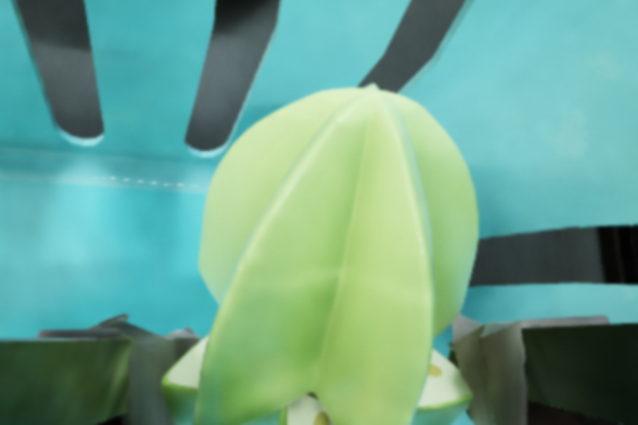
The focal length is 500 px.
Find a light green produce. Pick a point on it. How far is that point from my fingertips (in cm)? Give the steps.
Where the fingertips would meet: pixel (323, 343), depth ≈ 9.7 cm
Light green produce: pixel (350, 202), depth ≈ 5.9 cm
Ahead = object depth − fingertip depth = 5.9 − 9.7 = -3.8 cm
Right of the fingertips ≈ 0.2 cm
Down from the fingertips ≈ -2.8 cm
Distance = √(ahead² + right² + down²) = √((-3.8)² + 0.2² + (-2.8)²) = 4.7 cm
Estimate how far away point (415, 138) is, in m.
0.061
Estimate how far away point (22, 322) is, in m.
0.122
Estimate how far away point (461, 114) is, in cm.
11.1
